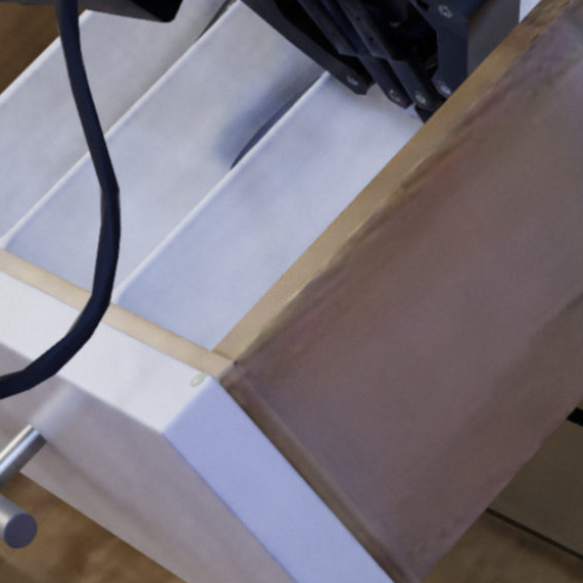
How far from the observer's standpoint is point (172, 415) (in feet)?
2.16

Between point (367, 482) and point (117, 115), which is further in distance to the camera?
point (117, 115)

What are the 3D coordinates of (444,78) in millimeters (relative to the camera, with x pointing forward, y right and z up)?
(798, 48, 67)

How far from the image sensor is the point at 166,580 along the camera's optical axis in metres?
2.16

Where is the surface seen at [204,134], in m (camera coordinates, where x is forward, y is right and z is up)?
(0.945, -0.032, 0.059)

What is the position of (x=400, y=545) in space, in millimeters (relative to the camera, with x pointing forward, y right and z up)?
(746, 32, -75)

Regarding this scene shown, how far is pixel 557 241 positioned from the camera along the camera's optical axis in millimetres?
752

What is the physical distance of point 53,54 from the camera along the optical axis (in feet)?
3.33

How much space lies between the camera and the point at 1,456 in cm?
84.3

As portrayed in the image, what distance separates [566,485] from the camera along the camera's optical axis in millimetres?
1705

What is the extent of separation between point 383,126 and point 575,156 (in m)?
0.14

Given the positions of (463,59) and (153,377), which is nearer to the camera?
(153,377)

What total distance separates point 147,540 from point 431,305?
175 millimetres

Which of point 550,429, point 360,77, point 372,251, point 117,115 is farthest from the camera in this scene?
point 117,115

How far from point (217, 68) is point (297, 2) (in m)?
0.09

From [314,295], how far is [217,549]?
0.09 m

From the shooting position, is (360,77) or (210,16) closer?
(360,77)

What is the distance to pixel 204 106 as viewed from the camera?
3.095ft

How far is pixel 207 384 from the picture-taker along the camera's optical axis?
2.164 feet

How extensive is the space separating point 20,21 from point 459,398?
37.4cm

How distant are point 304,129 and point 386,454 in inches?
6.44

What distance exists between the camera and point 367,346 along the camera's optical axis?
2.379ft

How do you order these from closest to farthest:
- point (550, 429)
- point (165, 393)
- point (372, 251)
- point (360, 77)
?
point (165, 393)
point (372, 251)
point (550, 429)
point (360, 77)
